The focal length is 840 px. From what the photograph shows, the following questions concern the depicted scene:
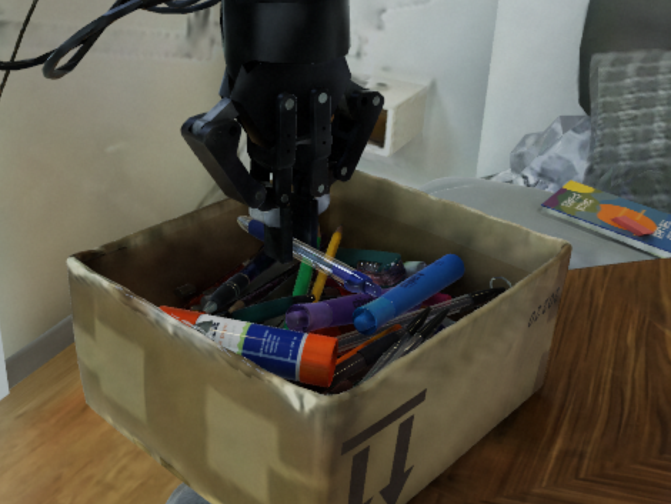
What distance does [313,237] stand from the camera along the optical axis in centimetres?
52.3

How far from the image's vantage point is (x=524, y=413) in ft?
1.799

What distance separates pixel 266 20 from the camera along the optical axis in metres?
0.435

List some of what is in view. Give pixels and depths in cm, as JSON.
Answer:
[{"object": "book", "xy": [606, 204], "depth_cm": 137.9}, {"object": "clear blue pen", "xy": [339, 273], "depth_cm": 48.7}, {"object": "blue marker", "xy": [410, 293], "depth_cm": 52.4}]

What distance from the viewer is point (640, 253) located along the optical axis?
4.136 ft

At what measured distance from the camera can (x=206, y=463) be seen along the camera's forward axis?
44.1 centimetres

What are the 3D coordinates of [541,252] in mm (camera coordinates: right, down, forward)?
(130, 0, 538)

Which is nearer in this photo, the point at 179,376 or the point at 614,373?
the point at 179,376

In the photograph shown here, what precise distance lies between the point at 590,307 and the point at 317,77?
0.317 m

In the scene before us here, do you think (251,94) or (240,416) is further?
(251,94)

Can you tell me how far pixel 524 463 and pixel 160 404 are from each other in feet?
0.716

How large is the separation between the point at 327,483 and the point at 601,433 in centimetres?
22.3

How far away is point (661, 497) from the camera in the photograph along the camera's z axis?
1.600ft

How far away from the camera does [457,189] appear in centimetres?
139.0

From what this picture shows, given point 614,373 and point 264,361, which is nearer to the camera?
point 264,361

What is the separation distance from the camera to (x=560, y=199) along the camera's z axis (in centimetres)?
136.3

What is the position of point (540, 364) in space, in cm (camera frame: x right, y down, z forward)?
(13.2, 7.3, 55.1)

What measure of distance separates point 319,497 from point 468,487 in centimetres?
12.4
